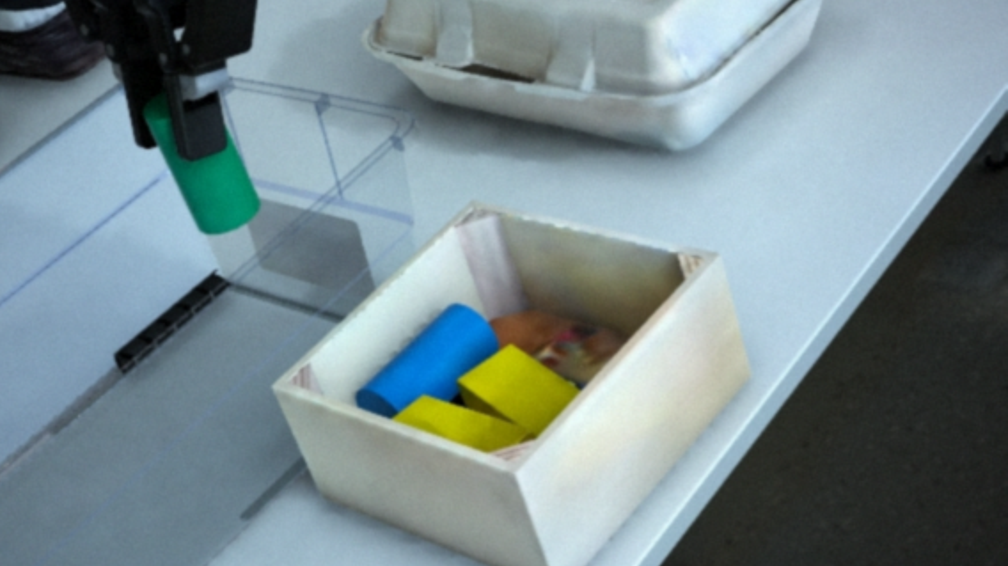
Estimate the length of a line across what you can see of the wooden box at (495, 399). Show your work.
Real size ≈ 15.3 cm
Edge pixels: (387, 523), (638, 236)
Size in pixels = sqrt((638 - 387)^2 + (523 - 236)^2) = 381 px
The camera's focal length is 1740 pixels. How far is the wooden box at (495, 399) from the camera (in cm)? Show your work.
Depth = focal length * real size / size in pixels = 1740 * 15.3 / 381 = 69.9 cm
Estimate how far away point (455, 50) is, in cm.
91.1
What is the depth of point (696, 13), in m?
0.823
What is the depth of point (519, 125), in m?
0.927
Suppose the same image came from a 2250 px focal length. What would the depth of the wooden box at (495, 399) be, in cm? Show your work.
Depth = focal length * real size / size in pixels = 2250 * 15.3 / 381 = 90.4 cm
